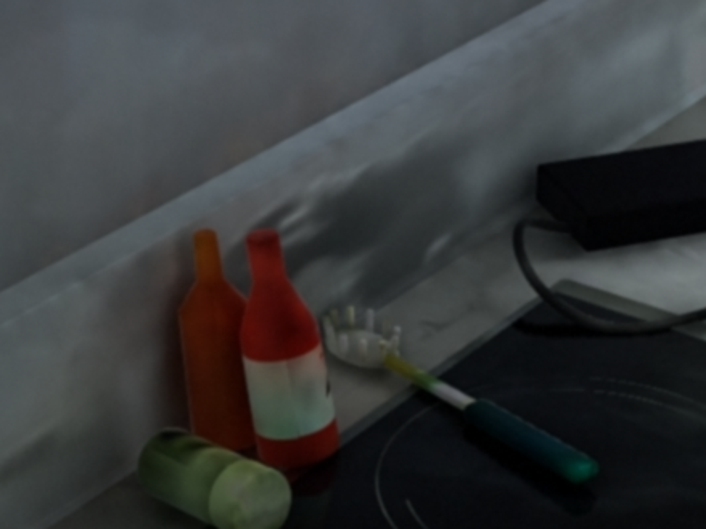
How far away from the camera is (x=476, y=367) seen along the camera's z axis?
106.7 centimetres

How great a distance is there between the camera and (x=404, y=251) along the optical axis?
1142 millimetres

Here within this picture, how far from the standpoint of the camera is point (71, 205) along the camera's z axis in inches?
37.45

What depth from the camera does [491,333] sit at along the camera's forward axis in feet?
3.60

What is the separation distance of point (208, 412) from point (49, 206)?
4.88 inches

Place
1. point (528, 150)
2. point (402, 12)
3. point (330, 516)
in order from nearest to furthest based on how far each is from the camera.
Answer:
point (330, 516) < point (402, 12) < point (528, 150)

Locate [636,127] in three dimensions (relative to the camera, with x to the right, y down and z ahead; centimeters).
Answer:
(16.6, -8.0, 131.5)

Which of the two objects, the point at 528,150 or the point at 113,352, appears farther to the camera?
the point at 528,150

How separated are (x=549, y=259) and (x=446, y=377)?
0.14 meters

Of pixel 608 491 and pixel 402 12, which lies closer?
pixel 608 491

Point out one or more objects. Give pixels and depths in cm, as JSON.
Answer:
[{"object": "red sauce bottle", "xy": [299, 377], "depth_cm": 97.4}, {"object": "toy jar", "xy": [229, 500], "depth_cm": 91.9}, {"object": "black power brick", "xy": [642, 209], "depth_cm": 117.8}, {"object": "toy pasta server", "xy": [562, 455], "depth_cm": 97.4}]

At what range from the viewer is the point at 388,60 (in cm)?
111.7

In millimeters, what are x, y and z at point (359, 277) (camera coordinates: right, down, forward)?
(3, 6, 1114)

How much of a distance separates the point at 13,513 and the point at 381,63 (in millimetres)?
306

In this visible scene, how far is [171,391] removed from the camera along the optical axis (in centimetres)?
101.3

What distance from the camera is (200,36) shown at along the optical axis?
3.247ft

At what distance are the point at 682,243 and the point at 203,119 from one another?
0.31m

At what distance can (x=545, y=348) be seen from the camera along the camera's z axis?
108.3 centimetres
